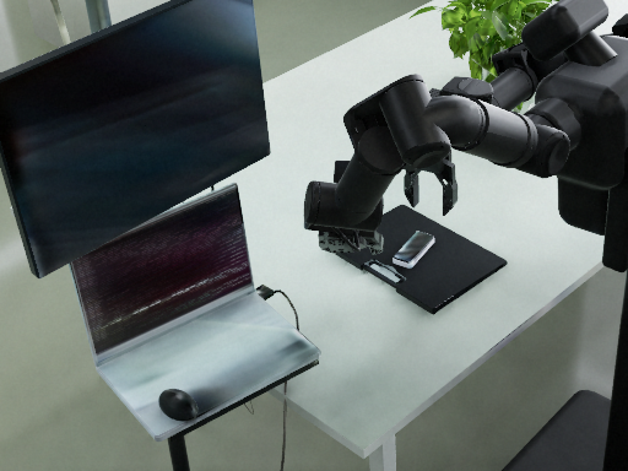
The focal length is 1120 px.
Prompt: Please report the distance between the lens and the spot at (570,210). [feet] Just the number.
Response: 6.9

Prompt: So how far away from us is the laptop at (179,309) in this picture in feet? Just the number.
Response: 7.0

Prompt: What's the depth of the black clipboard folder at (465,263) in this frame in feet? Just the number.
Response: 8.1

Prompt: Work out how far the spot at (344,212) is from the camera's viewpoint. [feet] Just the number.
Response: 6.1

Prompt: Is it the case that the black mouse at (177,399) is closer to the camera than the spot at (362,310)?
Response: Yep

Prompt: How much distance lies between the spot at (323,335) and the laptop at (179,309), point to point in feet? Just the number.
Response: 1.1

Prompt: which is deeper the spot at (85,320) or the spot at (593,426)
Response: spot at (593,426)

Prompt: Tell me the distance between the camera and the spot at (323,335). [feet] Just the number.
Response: 7.6

